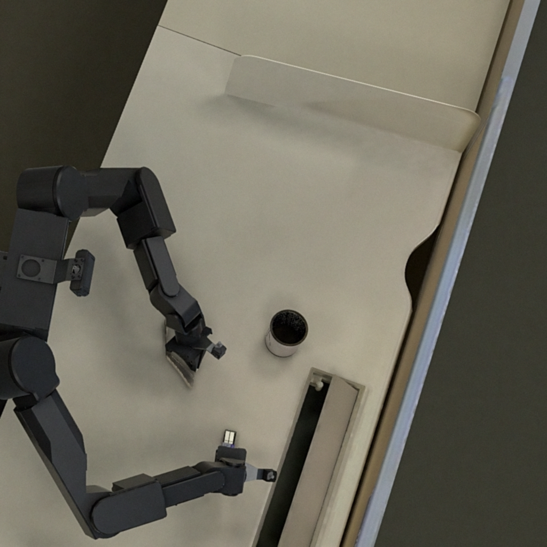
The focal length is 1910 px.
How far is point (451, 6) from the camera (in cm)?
497.6
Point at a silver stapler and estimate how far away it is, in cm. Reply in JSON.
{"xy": [188, 379], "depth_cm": 446.7}
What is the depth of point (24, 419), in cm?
395.4
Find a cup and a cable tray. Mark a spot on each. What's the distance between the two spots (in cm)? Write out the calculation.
Cup: at (287, 334), depth ~ 456.5 cm
Cable tray: at (318, 474), depth ~ 442.4 cm
Difference in the image plane ~ 32.7 cm
Depth difference = 456.5 - 442.4 = 14.1 cm
Straight-line distance = sqrt(difference in the image plane**2 + depth difference**2) = sqrt(32.7**2 + 14.1**2) = 35.6 cm
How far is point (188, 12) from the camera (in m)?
4.844
